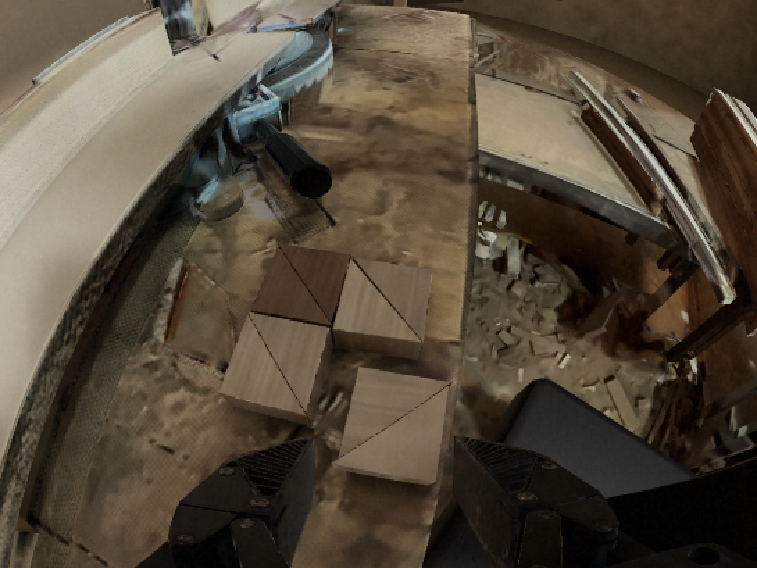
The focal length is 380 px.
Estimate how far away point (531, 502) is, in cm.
7.7
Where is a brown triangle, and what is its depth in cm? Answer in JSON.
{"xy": [324, 265], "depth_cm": 23.0}
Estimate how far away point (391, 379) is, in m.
0.191
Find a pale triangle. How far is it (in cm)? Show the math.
Position in the image: (365, 414)
Endpoints: (359, 366), (395, 422)
Size in pixels = sqrt((395 - 359)**2 + (422 - 366)**2) = 67 px
Real size ~ 3.5 cm
Distance = focal length * real size / size in pixels = 380 * 3.5 / 67 = 19.9 cm
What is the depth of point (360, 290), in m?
0.220
